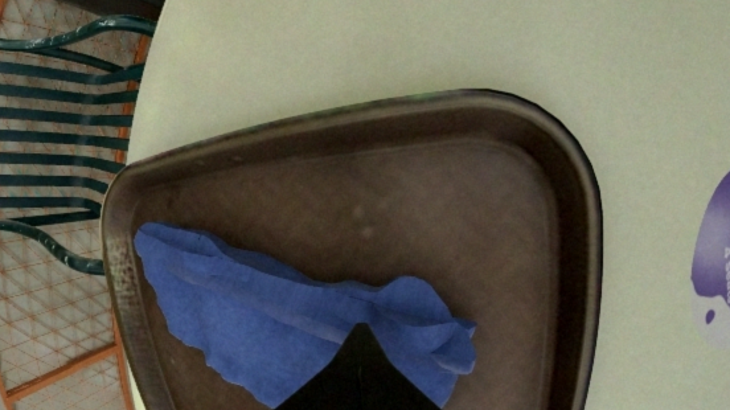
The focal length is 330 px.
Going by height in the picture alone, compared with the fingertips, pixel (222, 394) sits lower.
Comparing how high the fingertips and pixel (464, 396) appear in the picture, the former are higher.
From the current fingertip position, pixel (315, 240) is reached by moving 1 inch to the left, 0 inches up and 3 inches forward.
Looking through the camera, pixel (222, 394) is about 8 inches away.
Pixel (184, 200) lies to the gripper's left.
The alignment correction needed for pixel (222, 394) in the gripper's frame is 4 inches to the left and 5 inches down.
